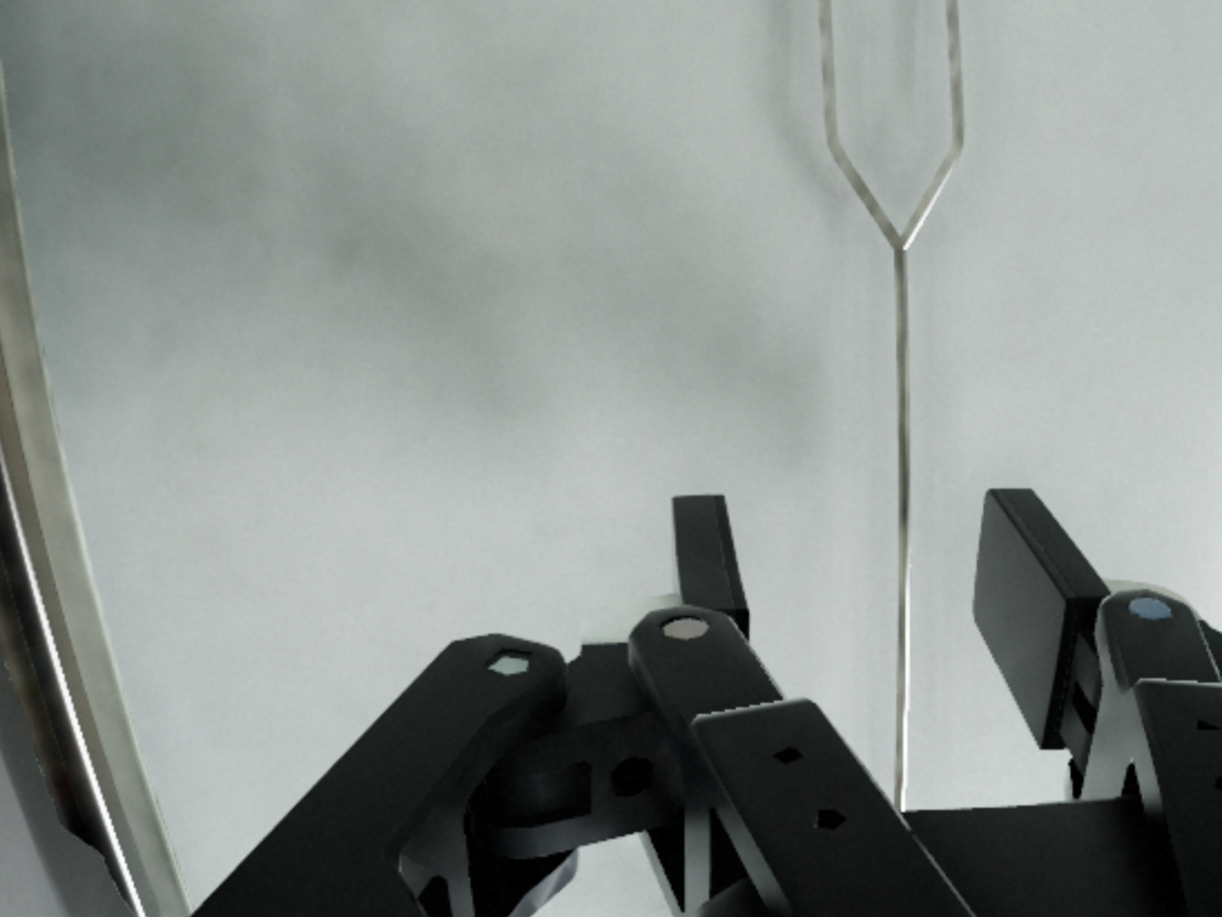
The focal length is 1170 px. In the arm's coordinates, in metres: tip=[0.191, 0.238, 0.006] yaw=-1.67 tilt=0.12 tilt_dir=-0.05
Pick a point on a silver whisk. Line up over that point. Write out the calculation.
Silver whisk: pixel (888, 230)
Going straight down, the gripper lands at: (823, 501)
Error right in the image ~ 0.007 m
Error up in the image ~ 0.046 m
Image right, in the arm's axes = (cos(yaw), sin(yaw)) = (cos(-1.67), sin(-1.67)) = (-0.099, -0.995)
Image up, in the arm's axes = (-sin(yaw), cos(yaw)) = (0.995, -0.099)
Move = error right * image right + error up * image up = 0.007 * (-0.099, -0.995) + 0.046 * (0.995, -0.099) = (0.045, -0.012) m
New position = tip + move = (0.191, 0.238) + (0.045, -0.012) = (0.236, 0.226) m
Length of the move = sqrt(0.045**2 + (-0.012)**2) = 0.047 m
Lined up before the move (within 0.02 m)? 0.047 >= 0.02, so no
